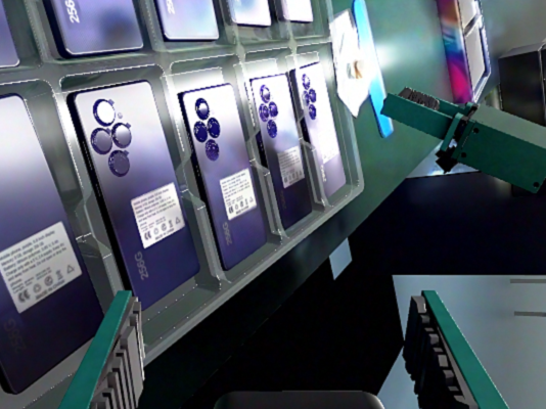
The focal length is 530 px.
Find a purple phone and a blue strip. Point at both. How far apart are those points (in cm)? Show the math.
Purple phone: pixel (151, 199), depth ~ 40.8 cm
Blue strip: pixel (359, 20), depth ~ 81.7 cm
Offset across the image ~ 37.3 cm
Depth offset = 81.7 - 40.8 = 40.9 cm
Straight-line distance = sqrt(offset across the image**2 + depth offset**2) = sqrt(37.3**2 + 40.9**2) = 55.4 cm
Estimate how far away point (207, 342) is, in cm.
47.2
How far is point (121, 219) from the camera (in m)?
0.382
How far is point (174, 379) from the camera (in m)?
0.434
